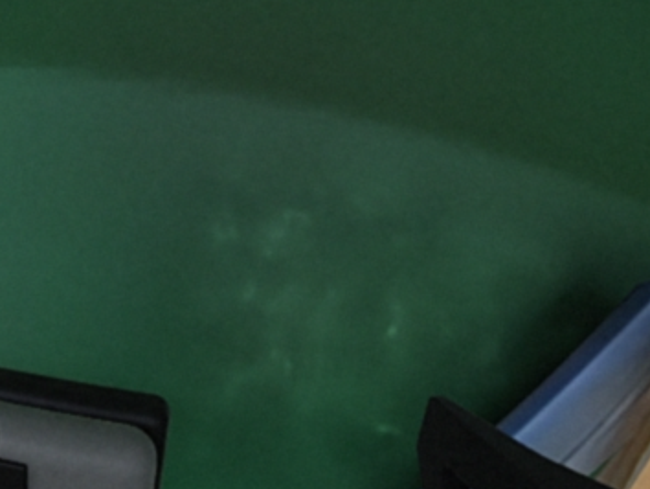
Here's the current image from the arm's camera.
Which one is closer to the lens, the surface at (568,482) or the surface at (52,381), in this image?
Answer:
the surface at (568,482)
I want to know how far the surface at (44,445) is from the camera. Measure in inches.
Answer:
approx. 21.9 inches
closer to camera: the surface at (78,421) or the surface at (470,440)?
Answer:
the surface at (470,440)
The surface at (111,443) — depth? Measure in inches.
Answer:
approx. 22.8 inches
